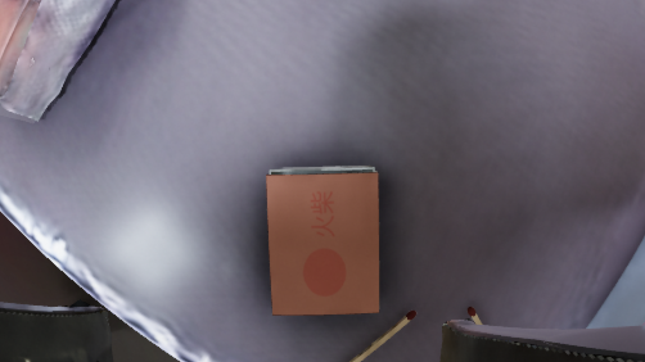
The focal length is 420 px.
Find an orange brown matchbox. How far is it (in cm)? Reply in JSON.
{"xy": [309, 262], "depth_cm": 12.9}
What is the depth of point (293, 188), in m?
0.131
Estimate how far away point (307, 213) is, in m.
0.130
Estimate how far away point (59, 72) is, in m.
0.140
